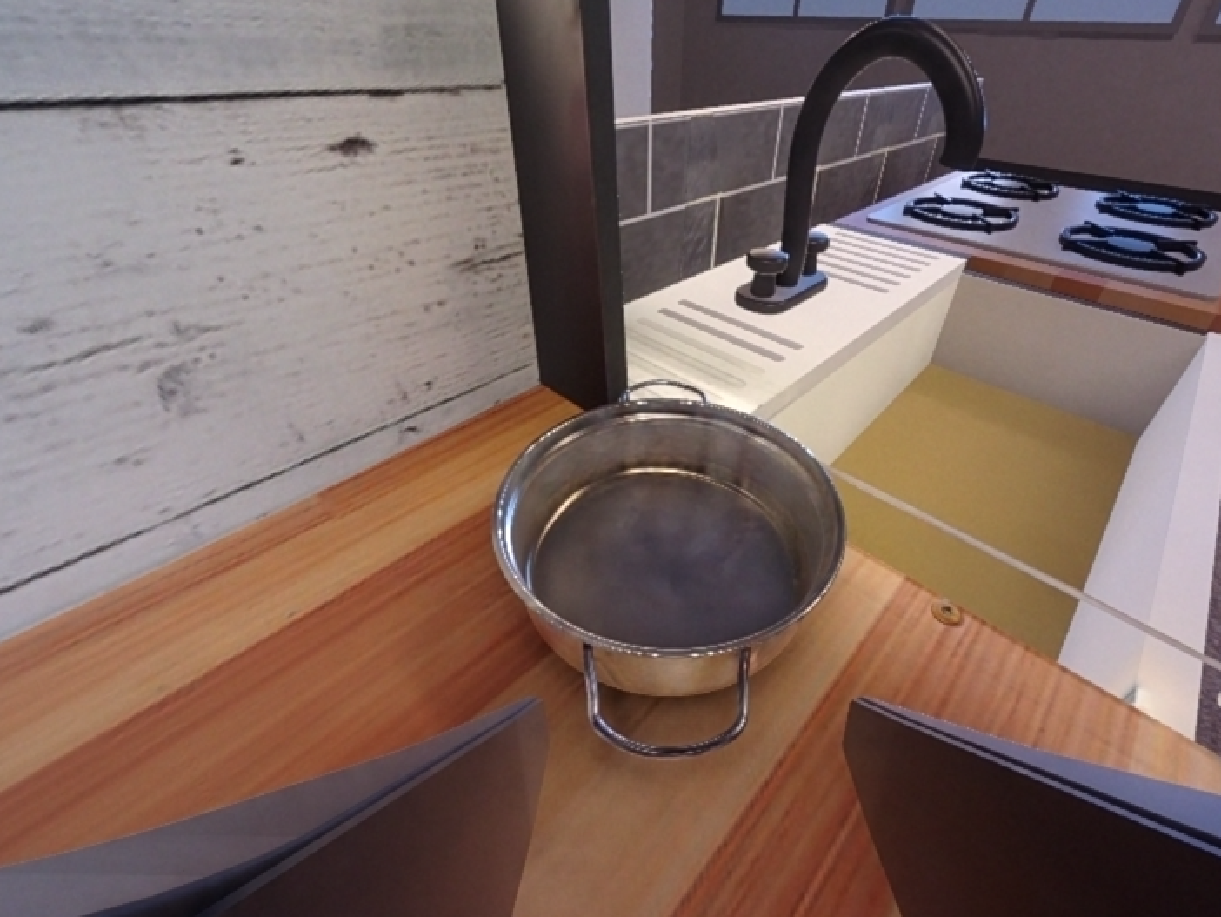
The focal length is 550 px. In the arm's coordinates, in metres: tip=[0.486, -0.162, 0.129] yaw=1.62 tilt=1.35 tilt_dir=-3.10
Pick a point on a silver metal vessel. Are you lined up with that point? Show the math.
Silver metal vessel: pixel (627, 510)
Going straight down, the gripper lands at: (683, 817)
Gap right in the image: about -0.017 m
Gap up in the image: about 0.089 m
Image right, in the arm's axes = (cos(yaw), sin(yaw)) = (cos(1.62), sin(1.62)) = (-0.049, 0.999)
Image up, in the arm's axes = (-sin(yaw), cos(yaw)) = (-0.999, -0.049)
Move = gap right * image right + gap up * image up = -0.017 * (-0.049, 0.999) + 0.089 * (-0.999, -0.049) = (-0.088, -0.021) m
New position = tip + move = (0.486, -0.162) + (-0.088, -0.021) = (0.398, -0.183) m
Distance to move = sqrt((-0.088)^2 + (-0.021)^2) = 0.090 m
Lined up (within 0.02 m)? 0.090 >= 0.02, so no
